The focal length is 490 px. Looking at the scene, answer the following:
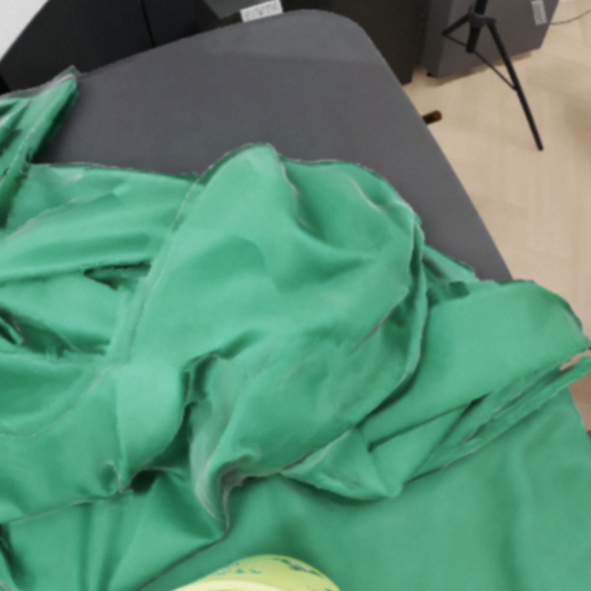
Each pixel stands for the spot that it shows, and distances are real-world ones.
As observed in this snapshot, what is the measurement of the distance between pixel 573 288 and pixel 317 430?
3.523 ft

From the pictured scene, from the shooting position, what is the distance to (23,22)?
91.2cm

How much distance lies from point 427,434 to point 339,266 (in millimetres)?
89

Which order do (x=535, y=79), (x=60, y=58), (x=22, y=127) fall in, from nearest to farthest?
(x=22, y=127), (x=60, y=58), (x=535, y=79)

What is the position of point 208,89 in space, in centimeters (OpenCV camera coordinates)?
(-6.9, -15.9, 35.5)

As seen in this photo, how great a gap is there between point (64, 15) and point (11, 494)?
0.85 meters

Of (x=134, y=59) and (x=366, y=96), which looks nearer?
(x=366, y=96)

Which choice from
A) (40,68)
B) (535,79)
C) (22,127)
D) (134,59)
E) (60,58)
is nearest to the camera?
(22,127)

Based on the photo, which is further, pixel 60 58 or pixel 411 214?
pixel 60 58

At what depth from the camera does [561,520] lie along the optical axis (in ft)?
0.69

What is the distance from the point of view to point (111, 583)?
21.1cm

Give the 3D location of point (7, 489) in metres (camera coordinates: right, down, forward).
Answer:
(-0.156, 0.098, 0.218)

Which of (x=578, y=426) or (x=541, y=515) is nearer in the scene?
(x=541, y=515)

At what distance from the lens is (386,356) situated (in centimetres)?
22.1

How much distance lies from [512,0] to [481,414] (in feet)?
4.35

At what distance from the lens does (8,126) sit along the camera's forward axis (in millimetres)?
324

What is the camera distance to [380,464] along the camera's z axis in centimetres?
21.4

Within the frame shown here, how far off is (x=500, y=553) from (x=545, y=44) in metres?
1.76

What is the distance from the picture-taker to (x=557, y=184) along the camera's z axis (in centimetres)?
116.9

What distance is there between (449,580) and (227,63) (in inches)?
15.25

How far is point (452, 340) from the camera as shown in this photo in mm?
224

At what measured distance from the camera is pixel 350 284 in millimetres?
213

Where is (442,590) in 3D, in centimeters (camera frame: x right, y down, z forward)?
(7.0, 14.4, 20.3)
